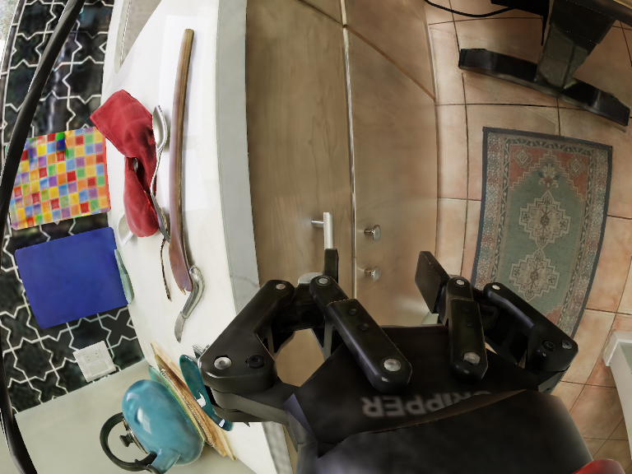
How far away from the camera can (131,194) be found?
0.325 m

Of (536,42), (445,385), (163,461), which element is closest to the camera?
(445,385)

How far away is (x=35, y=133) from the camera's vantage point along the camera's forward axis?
1.392 ft

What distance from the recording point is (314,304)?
4.60 inches

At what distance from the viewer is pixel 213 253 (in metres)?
0.267

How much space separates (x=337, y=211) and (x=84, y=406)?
88.2cm

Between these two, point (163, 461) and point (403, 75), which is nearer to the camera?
point (163, 461)

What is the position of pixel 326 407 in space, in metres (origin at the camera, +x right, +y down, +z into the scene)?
(0.003, 0.044, 0.062)

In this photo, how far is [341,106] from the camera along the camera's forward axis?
0.388 meters

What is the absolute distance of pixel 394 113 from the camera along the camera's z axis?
55.2cm

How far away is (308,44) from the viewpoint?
0.318m

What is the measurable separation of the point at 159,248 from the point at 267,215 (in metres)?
0.200

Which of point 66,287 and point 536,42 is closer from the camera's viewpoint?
point 66,287

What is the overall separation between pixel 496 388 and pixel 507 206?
3.208 ft

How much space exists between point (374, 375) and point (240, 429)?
0.434m

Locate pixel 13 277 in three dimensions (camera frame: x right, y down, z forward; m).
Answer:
(-0.801, 0.108, 0.412)

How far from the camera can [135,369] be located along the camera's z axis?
27.58 inches
